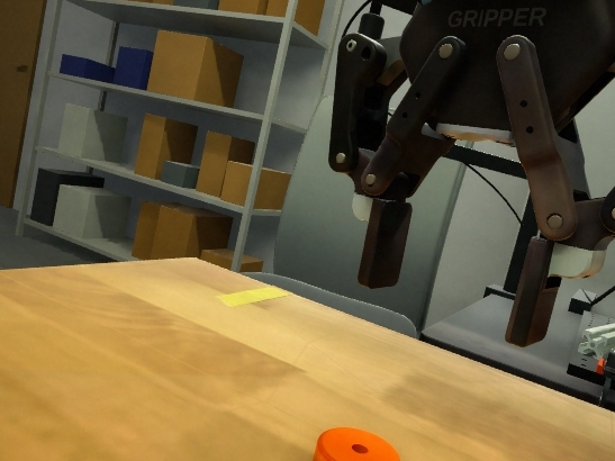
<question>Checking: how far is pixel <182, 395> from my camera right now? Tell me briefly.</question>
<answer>It's roughly 26.3 cm from the lens.</answer>
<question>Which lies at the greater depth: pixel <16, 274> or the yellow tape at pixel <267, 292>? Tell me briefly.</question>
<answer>I'd go with the yellow tape at pixel <267, 292>.</answer>
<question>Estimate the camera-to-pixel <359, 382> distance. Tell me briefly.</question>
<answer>It's roughly 32.3 cm from the lens.</answer>
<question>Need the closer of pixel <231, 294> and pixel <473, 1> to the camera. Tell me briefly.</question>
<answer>That would be pixel <473, 1>.</answer>
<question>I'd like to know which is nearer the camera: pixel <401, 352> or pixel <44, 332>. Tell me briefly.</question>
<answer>pixel <44, 332></answer>
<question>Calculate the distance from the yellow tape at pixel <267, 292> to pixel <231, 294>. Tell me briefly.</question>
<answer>About 4.0 cm, straight-line.</answer>
